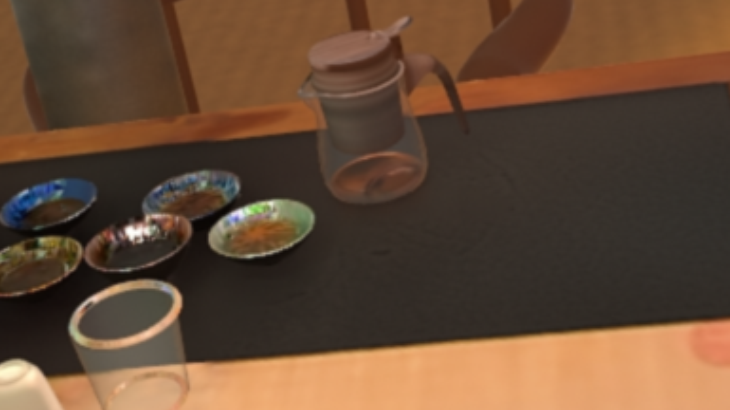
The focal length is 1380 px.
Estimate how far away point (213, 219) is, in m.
1.122
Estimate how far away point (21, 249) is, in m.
1.122
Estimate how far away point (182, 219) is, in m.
1.091
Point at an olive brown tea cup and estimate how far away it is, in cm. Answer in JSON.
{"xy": [35, 283], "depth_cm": 108.4}
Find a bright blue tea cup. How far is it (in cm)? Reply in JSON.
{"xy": [55, 207], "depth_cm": 119.9}
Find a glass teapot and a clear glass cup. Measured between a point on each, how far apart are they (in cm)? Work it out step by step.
Glass teapot: at (383, 154), depth: about 111.0 cm
Clear glass cup: at (110, 335), depth: about 94.7 cm
Offset in the image plane: about 22.1 cm
Depth offset = 111.0 - 94.7 = 16.3 cm
Total distance = sqrt(offset in the image plane^2 + depth offset^2) = sqrt(22.1^2 + 16.3^2) = 27.5 cm
